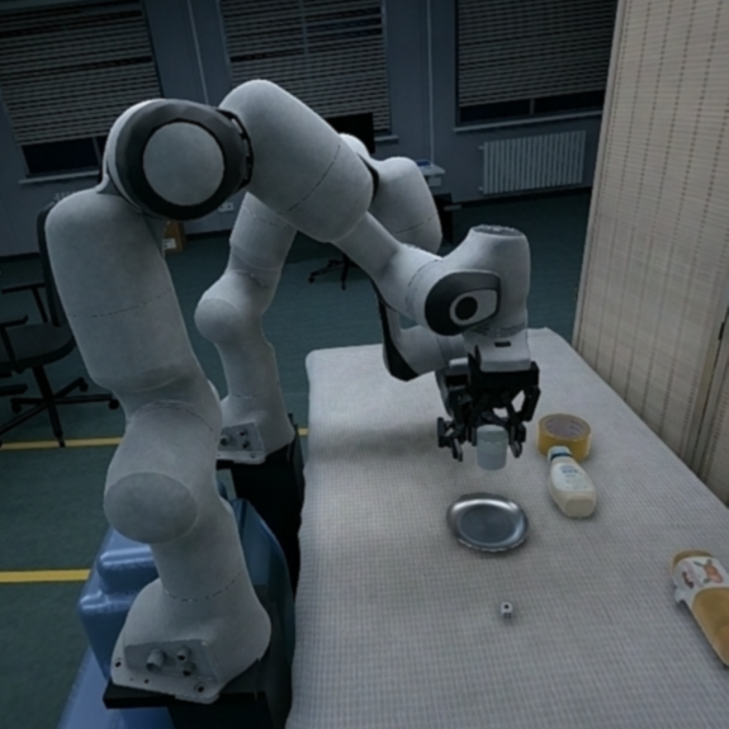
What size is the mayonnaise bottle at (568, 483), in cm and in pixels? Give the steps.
Actual span: about 12.4 cm
Opposite edges: (551, 457), (589, 514)
Span in the image = sqrt((589 - 551)^2 + (514 - 457)^2) = 69 px
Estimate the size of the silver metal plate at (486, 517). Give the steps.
Actual span: about 13.9 cm
Opposite edges: (445, 517), (529, 525)
Span in the image = sqrt((529 - 445)^2 + (525 - 517)^2) = 84 px
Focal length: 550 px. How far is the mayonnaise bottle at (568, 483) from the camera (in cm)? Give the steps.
Depth = focal length * actual span / span in the image = 550 * 12.4 / 69 = 98.8 cm
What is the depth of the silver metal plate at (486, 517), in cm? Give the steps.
Depth = focal length * actual span / span in the image = 550 * 13.9 / 84 = 91.0 cm
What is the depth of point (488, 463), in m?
0.878
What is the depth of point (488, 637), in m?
0.770
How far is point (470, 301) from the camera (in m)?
0.701
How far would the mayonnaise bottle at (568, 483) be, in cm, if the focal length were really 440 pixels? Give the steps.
Depth = focal length * actual span / span in the image = 440 * 12.4 / 69 = 79.1 cm
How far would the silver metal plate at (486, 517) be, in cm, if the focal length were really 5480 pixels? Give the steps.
Depth = focal length * actual span / span in the image = 5480 * 13.9 / 84 = 906.8 cm
